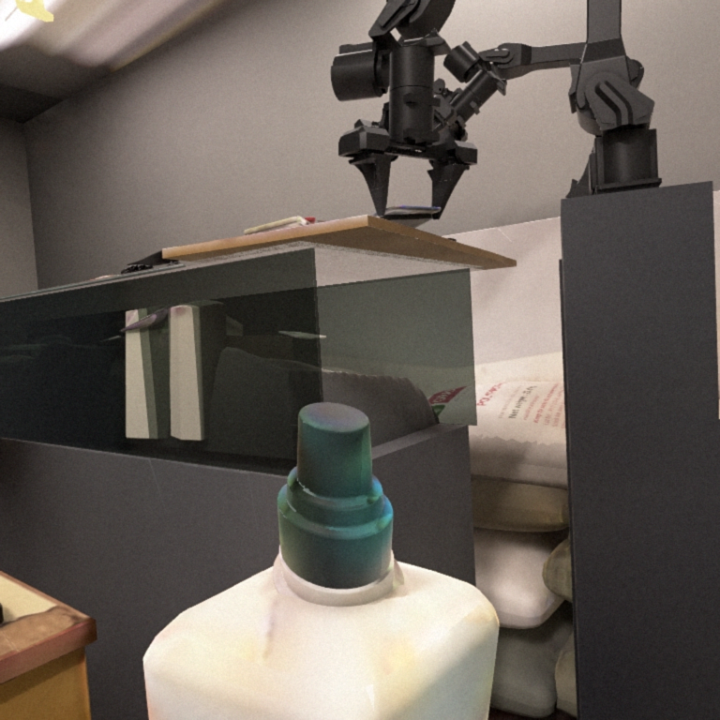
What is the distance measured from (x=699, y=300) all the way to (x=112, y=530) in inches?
38.93

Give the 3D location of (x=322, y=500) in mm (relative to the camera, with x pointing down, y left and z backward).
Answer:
(28, 7, -117)

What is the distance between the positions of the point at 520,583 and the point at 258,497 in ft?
2.876

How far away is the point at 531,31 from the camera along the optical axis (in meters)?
1.845

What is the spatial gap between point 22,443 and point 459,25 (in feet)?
6.075

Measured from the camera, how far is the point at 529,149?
73.94 inches

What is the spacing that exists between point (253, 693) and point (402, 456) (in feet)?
2.729

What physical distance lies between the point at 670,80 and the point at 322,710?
194.7 cm

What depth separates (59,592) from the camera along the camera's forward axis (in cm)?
118.8

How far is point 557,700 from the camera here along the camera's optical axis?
1.372 m

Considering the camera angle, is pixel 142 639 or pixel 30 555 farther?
pixel 30 555

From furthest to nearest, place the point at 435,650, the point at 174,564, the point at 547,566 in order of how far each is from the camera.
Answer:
the point at 547,566 > the point at 174,564 > the point at 435,650

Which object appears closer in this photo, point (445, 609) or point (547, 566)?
point (445, 609)

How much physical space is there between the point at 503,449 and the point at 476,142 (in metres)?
1.105

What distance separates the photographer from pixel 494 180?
1.956 m

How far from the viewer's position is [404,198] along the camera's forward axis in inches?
85.43

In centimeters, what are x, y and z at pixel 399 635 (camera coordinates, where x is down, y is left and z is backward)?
(5.7, -0.8, -12.1)

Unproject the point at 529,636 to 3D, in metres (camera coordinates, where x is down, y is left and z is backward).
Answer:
(0.709, -0.435, -1.494)

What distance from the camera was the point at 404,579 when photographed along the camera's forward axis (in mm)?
138

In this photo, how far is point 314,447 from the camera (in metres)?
0.114

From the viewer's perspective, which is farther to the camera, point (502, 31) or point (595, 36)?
point (502, 31)

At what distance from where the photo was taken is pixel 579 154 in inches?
70.33

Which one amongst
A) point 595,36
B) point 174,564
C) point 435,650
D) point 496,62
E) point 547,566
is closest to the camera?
point 435,650
